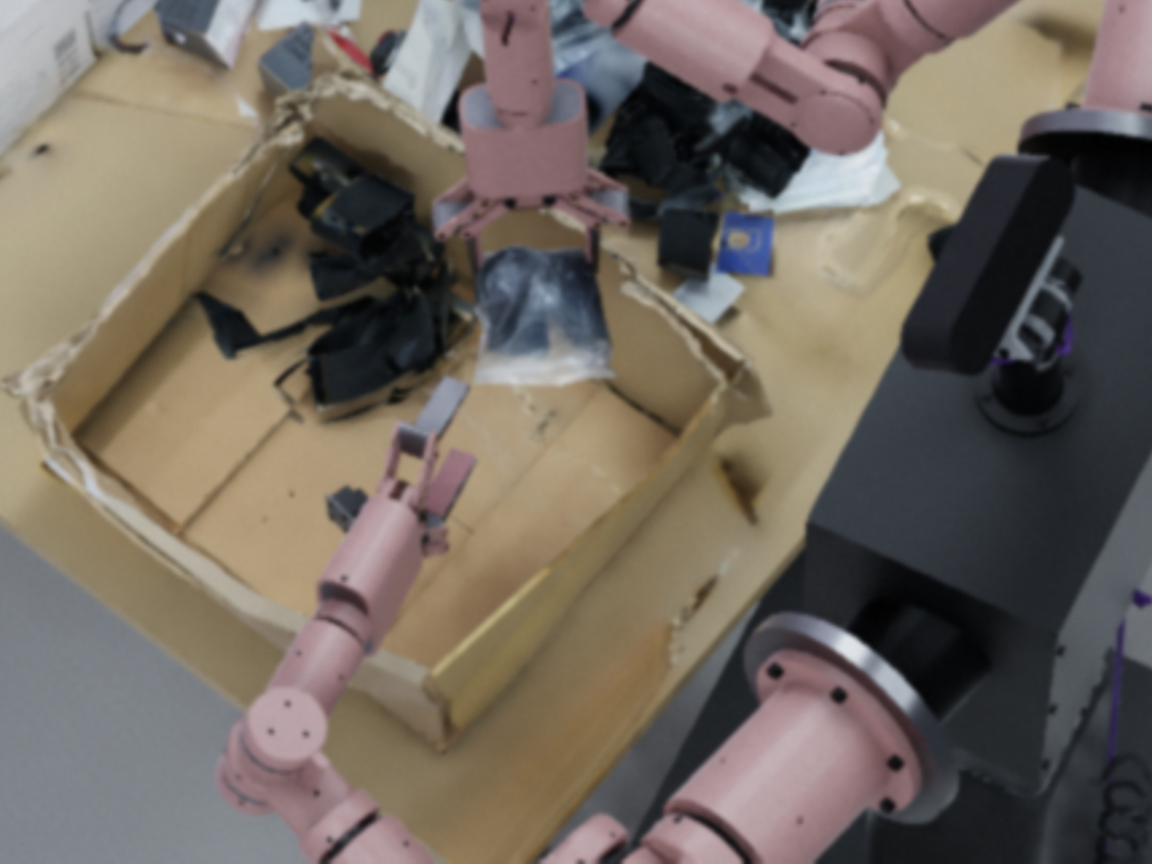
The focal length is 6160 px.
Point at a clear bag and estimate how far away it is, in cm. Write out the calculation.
Position in the image: (519, 344)
Opposite edges: (543, 250), (543, 383)
Size in pixels = 383 − 250 = 133 px
Physical size ≈ 9.9 cm
Depth = focal length × physical size / size in pixels = 6160 × 9.9 / 133 = 458.5 cm
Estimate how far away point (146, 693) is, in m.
5.462
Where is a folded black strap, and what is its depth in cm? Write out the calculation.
Position in the image: (374, 347)
Opposite edges: (311, 381), (465, 300)
Size in pixels = √((465 − 311)² + (381 − 300)²) = 174 px
Physical size ≈ 13.7 cm
Depth = focal length × physical size / size in pixels = 6160 × 13.7 / 174 = 485.0 cm
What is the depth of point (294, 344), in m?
4.757
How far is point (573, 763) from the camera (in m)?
4.630
